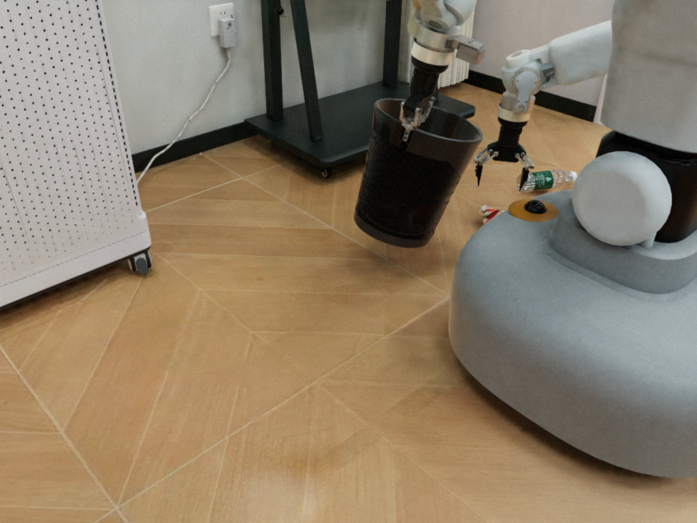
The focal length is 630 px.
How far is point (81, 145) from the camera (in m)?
1.238
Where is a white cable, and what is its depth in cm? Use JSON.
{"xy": [203, 104], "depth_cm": 194.8}
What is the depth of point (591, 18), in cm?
219.1
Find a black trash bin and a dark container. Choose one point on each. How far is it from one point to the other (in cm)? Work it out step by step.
Black trash bin: at (390, 202), depth ≈ 131.7 cm
Dark container: at (434, 143), depth ≈ 122.6 cm
Offset across the image ≈ 13.4 cm
Depth offset = 131.7 - 122.6 = 9.1 cm
Total distance = √(offset across the image² + depth offset²) = √(13.4² + 9.1²) = 16.2 cm
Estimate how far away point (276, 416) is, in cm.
111.2
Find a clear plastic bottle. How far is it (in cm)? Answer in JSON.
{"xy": [538, 180], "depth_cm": 181.5}
